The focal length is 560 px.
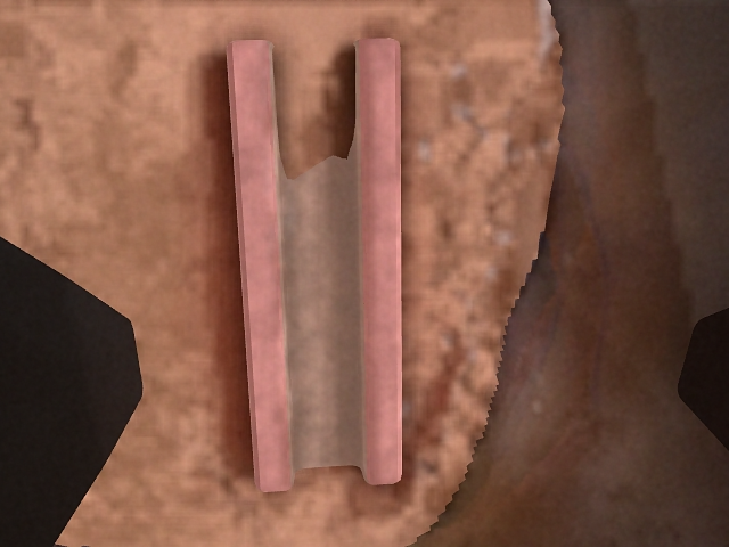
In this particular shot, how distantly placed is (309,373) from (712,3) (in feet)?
0.50

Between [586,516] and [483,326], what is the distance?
7.3 cm

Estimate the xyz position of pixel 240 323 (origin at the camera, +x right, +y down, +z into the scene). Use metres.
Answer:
(-0.039, 0.015, 0.173)

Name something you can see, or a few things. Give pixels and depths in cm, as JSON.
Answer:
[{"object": "pink grey block", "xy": [344, 229], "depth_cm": 16.8}]

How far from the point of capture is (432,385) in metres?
0.18

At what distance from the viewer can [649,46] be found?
16.2 cm

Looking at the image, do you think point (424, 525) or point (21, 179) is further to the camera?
point (424, 525)

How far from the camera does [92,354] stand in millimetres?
60

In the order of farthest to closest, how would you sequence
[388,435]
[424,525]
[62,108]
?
[424,525] → [388,435] → [62,108]

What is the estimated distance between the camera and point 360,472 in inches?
7.41

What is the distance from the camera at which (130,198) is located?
0.505ft

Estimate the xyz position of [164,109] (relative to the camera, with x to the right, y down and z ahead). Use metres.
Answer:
(-0.055, -0.045, 0.152)

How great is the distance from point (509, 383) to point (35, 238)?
15.5 centimetres

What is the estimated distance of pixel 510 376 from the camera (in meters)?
0.20

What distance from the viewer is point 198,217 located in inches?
6.34

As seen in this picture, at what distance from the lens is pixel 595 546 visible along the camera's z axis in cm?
18.8

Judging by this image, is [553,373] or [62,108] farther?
[553,373]

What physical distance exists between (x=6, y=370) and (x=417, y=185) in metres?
0.14
